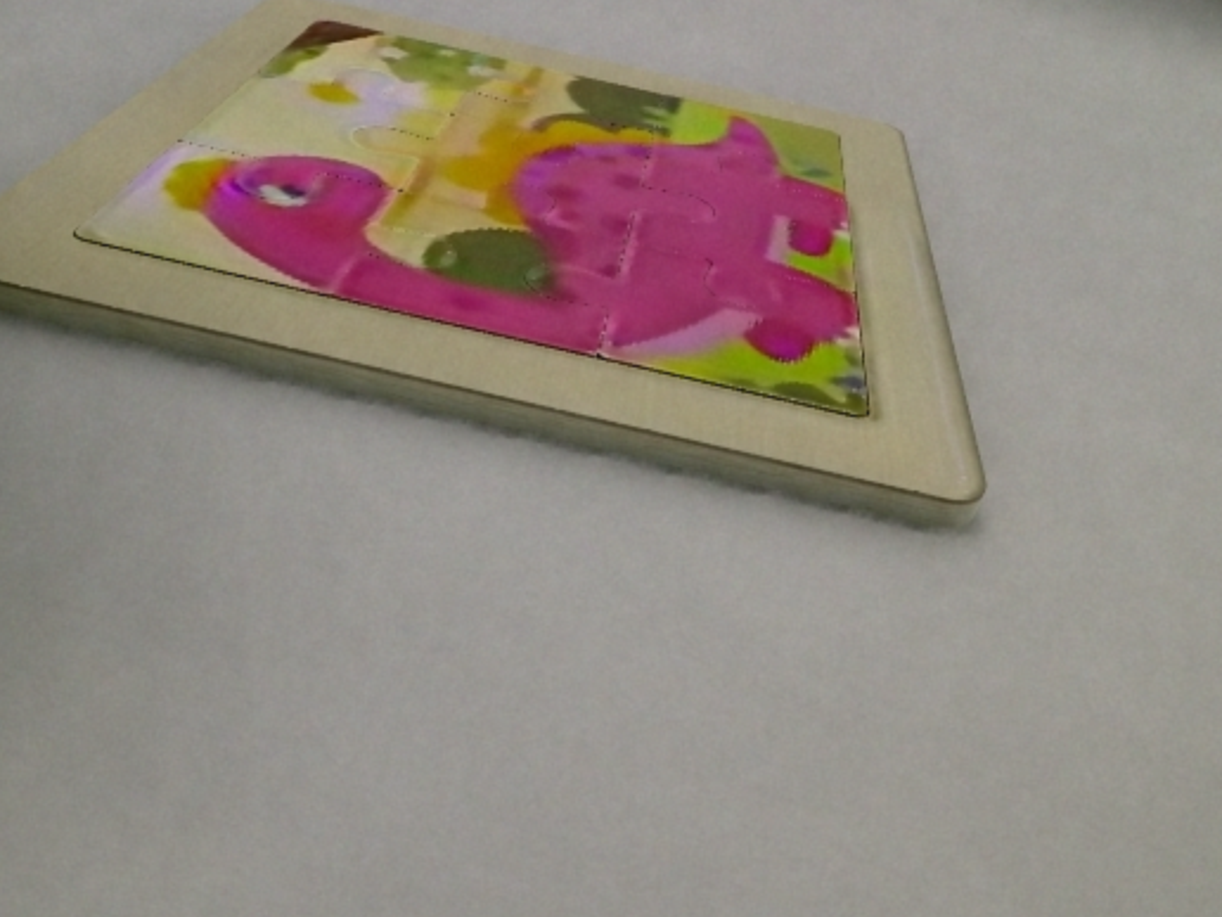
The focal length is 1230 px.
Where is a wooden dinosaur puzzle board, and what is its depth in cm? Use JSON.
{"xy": [891, 456], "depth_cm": 12.5}
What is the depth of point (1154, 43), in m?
0.310
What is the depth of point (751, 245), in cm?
16.0
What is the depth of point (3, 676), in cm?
8.9
